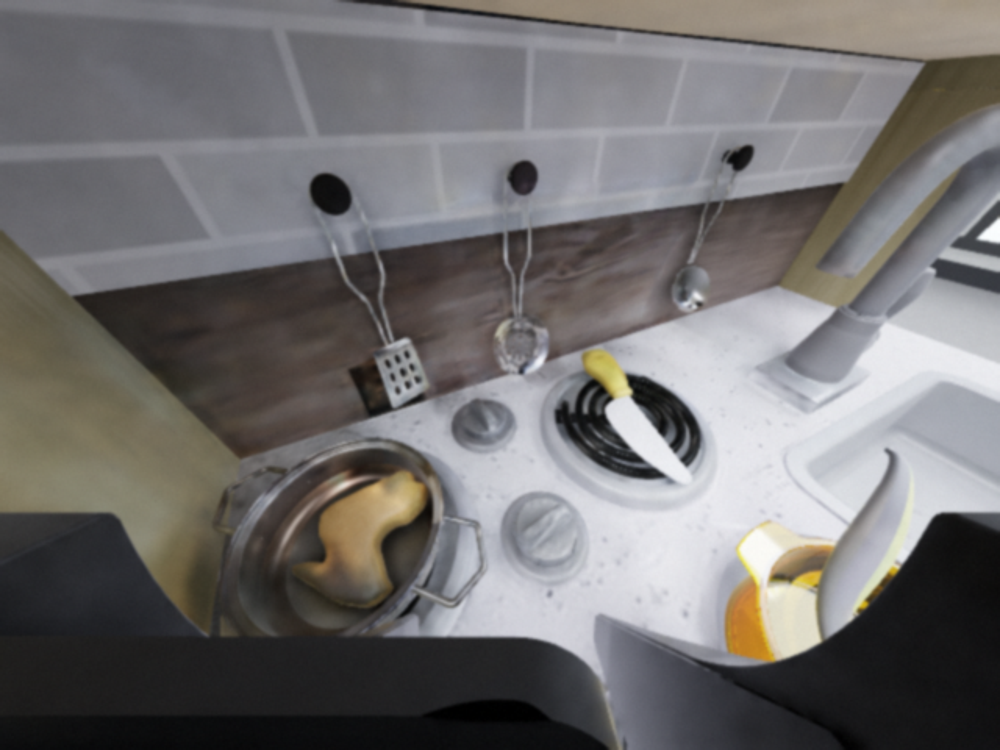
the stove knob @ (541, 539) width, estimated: 36 millimetres
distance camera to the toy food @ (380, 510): 157 millimetres
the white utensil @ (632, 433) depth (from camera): 215 millimetres
